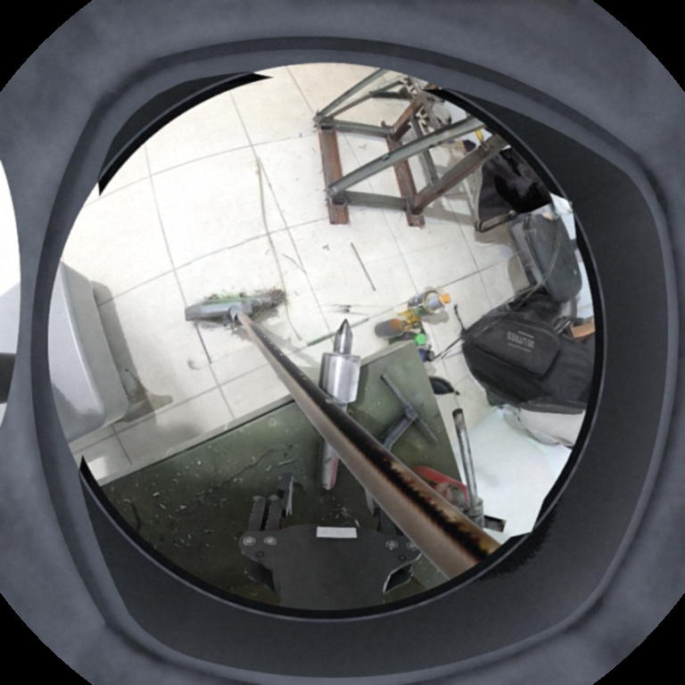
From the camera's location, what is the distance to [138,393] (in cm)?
81.7

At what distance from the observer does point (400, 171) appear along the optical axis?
3.865ft

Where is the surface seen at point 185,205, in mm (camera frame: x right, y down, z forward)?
(-587, -510, 898)

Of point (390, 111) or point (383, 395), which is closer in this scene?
point (383, 395)

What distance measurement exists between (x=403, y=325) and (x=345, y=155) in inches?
32.87

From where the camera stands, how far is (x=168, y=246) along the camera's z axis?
87.5cm

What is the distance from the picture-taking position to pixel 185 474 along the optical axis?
18.8 centimetres

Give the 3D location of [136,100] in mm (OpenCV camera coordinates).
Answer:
(-12, -14, 10)

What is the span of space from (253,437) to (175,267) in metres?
0.91

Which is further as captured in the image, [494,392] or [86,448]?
[494,392]

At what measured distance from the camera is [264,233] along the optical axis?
39.43 inches

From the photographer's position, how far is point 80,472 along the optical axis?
0.01 metres

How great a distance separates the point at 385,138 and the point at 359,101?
0.30 metres

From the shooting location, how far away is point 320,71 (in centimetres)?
113.1

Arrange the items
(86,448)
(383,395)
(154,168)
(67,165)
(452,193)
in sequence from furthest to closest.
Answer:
(452,193) → (154,168) → (86,448) → (383,395) → (67,165)

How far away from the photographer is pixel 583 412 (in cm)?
68.6

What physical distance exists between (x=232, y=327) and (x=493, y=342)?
1.00 metres
